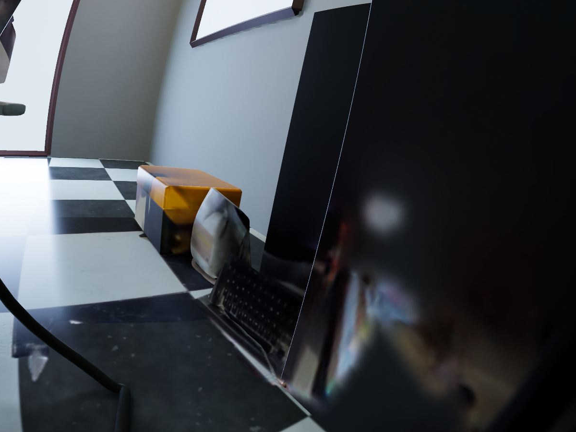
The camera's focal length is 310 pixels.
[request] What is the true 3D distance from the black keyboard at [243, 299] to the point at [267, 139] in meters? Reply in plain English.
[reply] 0.805 m or so.
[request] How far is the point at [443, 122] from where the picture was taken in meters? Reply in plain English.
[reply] I'd say 0.284 m.
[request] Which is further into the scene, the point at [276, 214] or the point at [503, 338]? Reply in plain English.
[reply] The farther one is the point at [276, 214].
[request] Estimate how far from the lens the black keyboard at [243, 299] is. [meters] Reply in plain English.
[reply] Roughly 0.611 m.
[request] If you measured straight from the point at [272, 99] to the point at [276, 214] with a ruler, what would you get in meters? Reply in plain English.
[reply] Roughly 0.720 m in a straight line.
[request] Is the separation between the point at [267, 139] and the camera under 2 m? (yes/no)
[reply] Yes
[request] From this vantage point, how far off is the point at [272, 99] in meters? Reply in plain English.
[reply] That's 1.222 m.
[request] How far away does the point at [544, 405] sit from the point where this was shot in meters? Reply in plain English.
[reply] 0.185 m or so.
